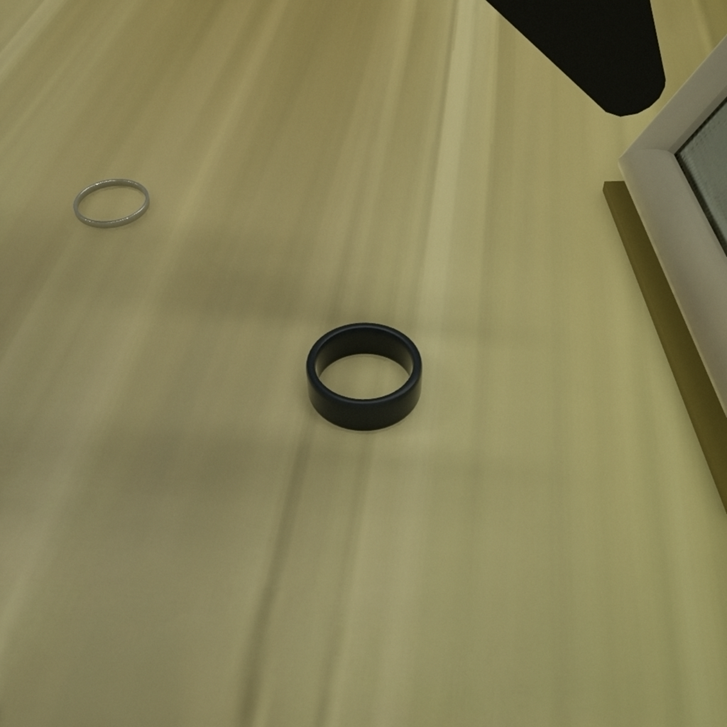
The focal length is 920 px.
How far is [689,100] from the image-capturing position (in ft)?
0.67

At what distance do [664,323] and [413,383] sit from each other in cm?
5.9

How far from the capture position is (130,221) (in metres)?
0.23

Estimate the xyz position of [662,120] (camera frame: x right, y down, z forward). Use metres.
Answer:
(0.069, -0.056, 0.211)

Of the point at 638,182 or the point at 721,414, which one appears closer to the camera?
the point at 721,414

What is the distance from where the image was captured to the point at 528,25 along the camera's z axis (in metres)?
0.10

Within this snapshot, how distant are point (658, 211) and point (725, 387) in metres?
0.05

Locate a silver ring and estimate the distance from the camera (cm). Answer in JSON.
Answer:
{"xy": [133, 216], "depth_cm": 22.6}

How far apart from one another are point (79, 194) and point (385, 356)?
0.314 feet

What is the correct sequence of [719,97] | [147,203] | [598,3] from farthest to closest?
[147,203] → [719,97] → [598,3]

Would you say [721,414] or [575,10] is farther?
[721,414]

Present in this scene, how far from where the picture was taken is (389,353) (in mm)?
192

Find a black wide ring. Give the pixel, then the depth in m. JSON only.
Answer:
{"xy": [355, 409], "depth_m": 0.175}

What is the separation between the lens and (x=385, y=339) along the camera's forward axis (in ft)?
0.62

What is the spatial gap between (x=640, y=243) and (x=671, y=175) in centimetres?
1.8

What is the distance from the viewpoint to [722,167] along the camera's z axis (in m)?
0.20

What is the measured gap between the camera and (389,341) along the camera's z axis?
189 millimetres

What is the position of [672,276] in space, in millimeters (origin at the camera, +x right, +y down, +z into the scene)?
(64, -18, 191)

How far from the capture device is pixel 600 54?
105mm
